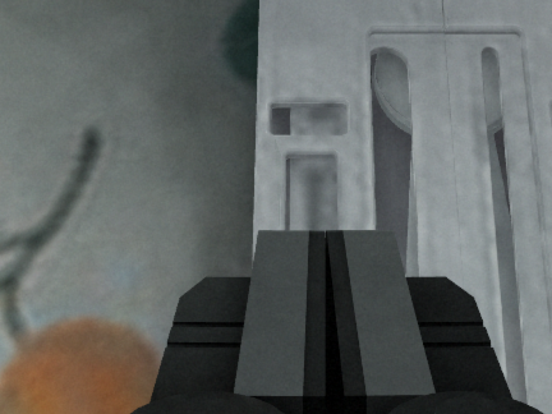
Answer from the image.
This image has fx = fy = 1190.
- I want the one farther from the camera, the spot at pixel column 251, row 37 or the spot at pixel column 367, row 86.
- The spot at pixel column 251, row 37.
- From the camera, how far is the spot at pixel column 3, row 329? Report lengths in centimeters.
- 19.2 cm.
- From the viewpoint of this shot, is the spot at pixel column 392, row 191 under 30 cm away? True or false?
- True.
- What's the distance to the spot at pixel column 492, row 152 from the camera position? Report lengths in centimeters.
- 18.4 cm.
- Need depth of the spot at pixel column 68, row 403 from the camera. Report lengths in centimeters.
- 18.5 cm.
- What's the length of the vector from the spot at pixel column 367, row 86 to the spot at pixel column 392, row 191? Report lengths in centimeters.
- 1.9 cm.
